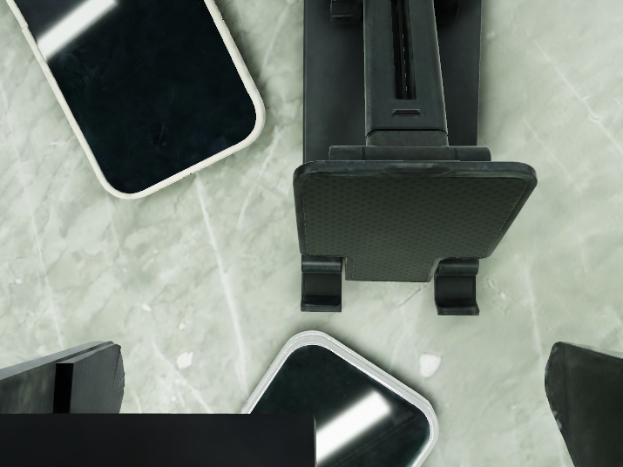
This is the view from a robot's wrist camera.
the black phone stand at (x=413, y=91) side relative to gripper (left/right)	right
the phone at (x=153, y=109) side relative to gripper (left/right)	left
the surface at (x=572, y=465) side relative to gripper (left/right)	right
the surface at (x=357, y=418) side relative to gripper (left/right)	right
the surface at (x=132, y=262) side relative to gripper (left/right)	left
